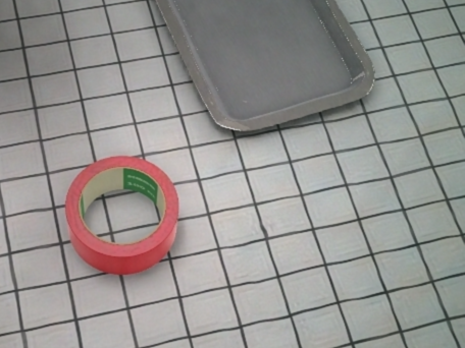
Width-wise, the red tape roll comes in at 3.9 in.
